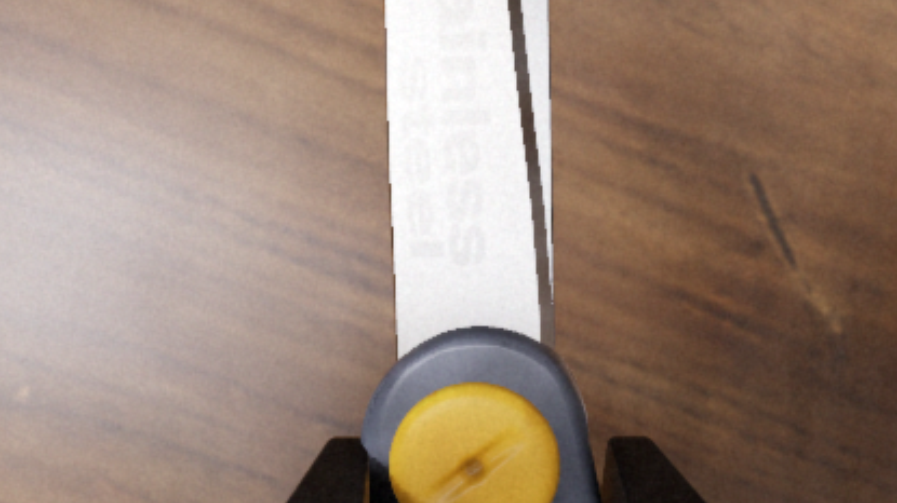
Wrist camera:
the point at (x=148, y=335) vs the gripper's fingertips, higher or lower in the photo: higher
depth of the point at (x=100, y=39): 21.0 centimetres
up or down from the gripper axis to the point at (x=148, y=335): down
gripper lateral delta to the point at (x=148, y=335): left: 6.0 centimetres
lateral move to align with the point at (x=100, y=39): left: 6.9 centimetres
